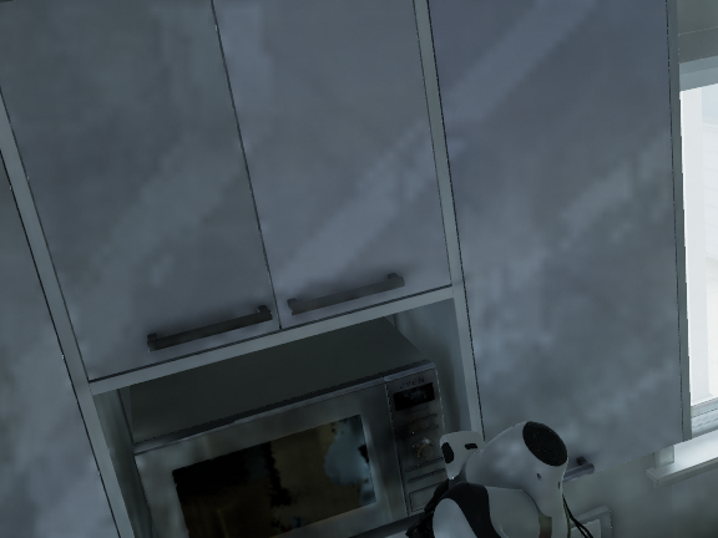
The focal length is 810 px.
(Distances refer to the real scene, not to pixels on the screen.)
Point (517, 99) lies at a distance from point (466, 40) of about 12cm.
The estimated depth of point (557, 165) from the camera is 125cm.
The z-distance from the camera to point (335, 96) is 112cm.
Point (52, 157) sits 104cm from the camera.
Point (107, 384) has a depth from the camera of 114cm.
